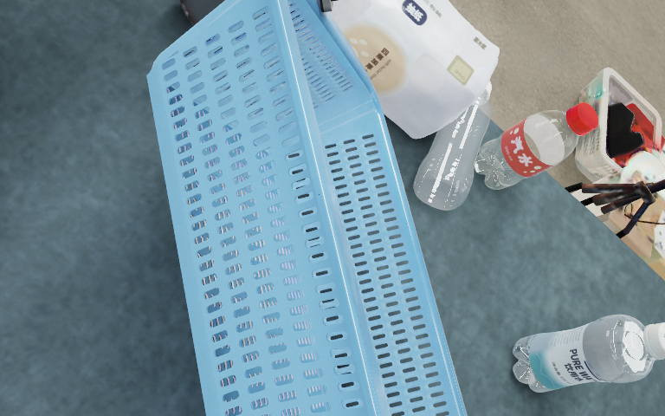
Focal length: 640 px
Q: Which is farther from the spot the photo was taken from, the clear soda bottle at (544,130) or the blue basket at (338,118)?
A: the clear soda bottle
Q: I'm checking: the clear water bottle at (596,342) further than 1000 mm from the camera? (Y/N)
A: N
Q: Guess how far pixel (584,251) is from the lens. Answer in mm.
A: about 787 mm
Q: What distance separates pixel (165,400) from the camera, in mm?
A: about 486 mm
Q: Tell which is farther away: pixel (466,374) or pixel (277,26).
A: pixel (466,374)
